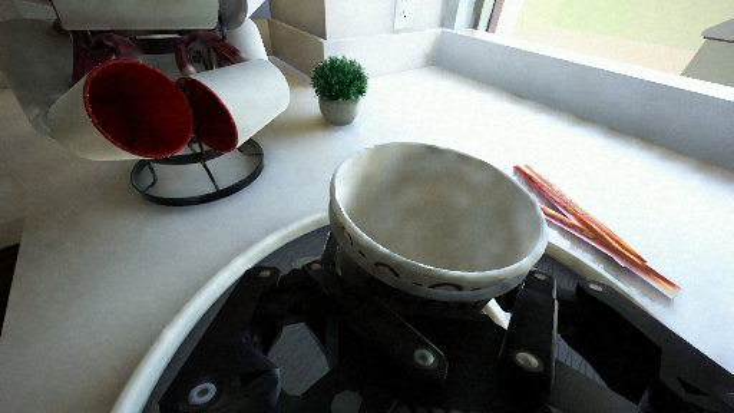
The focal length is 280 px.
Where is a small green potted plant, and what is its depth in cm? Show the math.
Location: (350, 88)
Edge pixels: (318, 100), (366, 76)
Size in pixels = √((366 - 318)² + (100 - 76)²) = 54 px
Physical size ≈ 10.7 cm
Depth = focal length × physical size / size in pixels = 280 × 10.7 / 54 = 55.5 cm
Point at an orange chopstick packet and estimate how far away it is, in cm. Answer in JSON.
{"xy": [632, 261], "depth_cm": 33.4}
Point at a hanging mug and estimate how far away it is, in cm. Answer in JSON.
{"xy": [257, 101], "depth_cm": 32.6}
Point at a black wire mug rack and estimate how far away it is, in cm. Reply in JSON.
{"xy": [235, 188], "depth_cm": 41.1}
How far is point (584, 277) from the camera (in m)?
0.297
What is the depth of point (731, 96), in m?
0.513
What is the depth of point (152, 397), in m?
0.204
